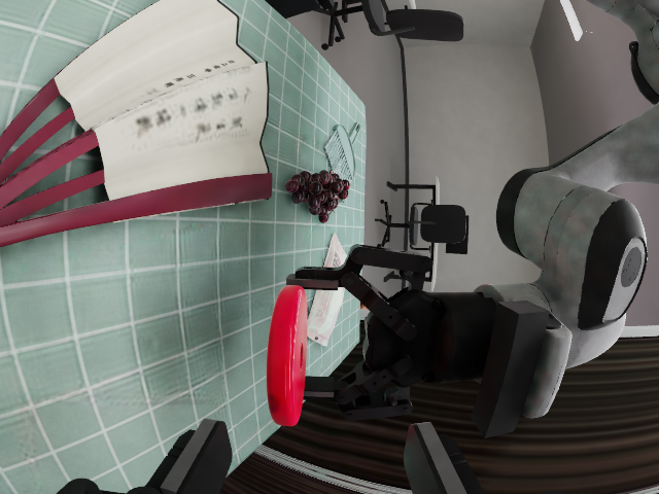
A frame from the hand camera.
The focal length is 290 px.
Seen from the camera, the light green utensil seen at (343, 146) lies at a depth of 50cm.
Looking at the folding hand fan seen at (202, 99) and the red round disc seen at (288, 324), the one further back is the folding hand fan.
The estimated depth of the spot at (404, 300) from the camera is 20cm.
In terms of distance to the camera, between the spot at (599, 388) and the spot at (570, 271) the larger belongs to the spot at (599, 388).
Of the spot at (206, 340) and the spot at (548, 337), the camera is closer to the spot at (548, 337).
The estimated depth of the spot at (153, 464) from the camera is 17cm.
From where the picture was taken, the spot at (245, 318) is about 30cm away.
Taking depth into account, the spot at (548, 337) and the folding hand fan seen at (202, 99) are 29cm apart.
